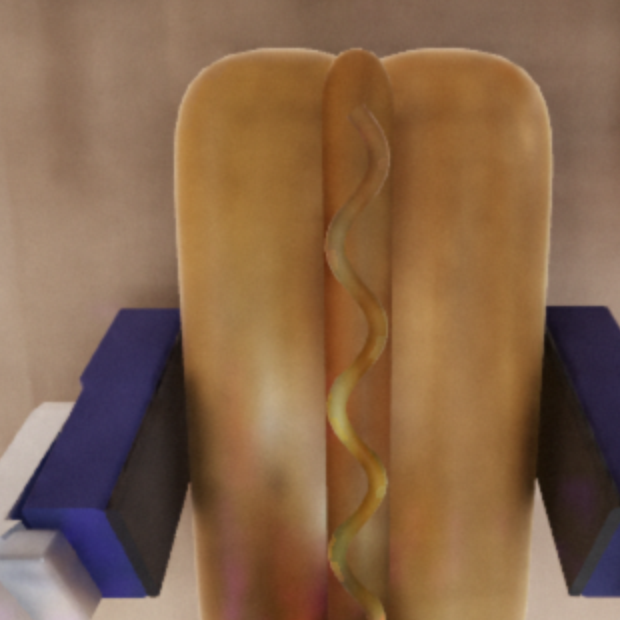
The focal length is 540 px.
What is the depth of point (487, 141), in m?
0.063
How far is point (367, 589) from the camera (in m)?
0.071
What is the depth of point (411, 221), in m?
0.065
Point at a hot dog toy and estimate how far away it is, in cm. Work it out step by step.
Position in the image: (345, 315)
Opposite edges: (182, 342), (543, 342)
Apparent size = 543 − 182 = 361 px
Real size ≈ 4.7 cm
Distance from the camera = focal length × real size ÷ apparent size = 540 × 4.7 ÷ 361 = 7.0 cm
